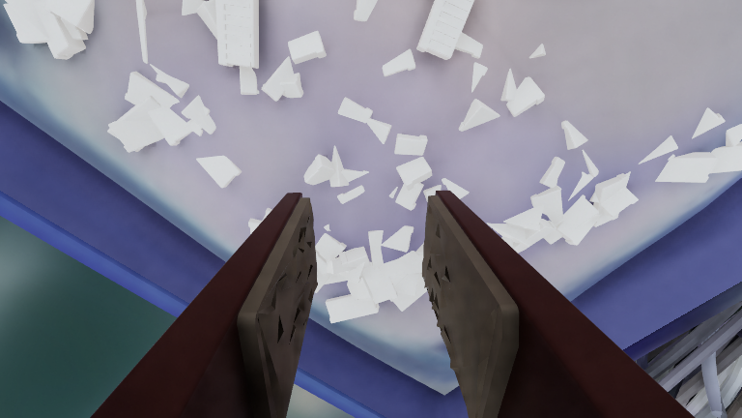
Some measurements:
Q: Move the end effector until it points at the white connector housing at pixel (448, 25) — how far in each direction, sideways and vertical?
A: Right by 2.2 centimetres and up by 4.9 centimetres
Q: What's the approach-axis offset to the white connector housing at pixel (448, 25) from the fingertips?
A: About 2.7 centimetres
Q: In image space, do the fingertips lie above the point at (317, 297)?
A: Yes
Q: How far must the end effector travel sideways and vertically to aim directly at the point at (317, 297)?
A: Left by 2.1 centimetres and down by 4.6 centimetres
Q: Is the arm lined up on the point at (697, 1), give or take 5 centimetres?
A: No
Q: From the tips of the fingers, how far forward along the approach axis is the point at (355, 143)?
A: About 3.1 centimetres
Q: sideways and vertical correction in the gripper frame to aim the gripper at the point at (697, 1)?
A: Right by 8.3 centimetres and up by 5.4 centimetres
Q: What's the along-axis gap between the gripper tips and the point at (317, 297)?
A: About 3.6 centimetres
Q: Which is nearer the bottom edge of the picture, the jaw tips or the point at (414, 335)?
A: The point at (414, 335)
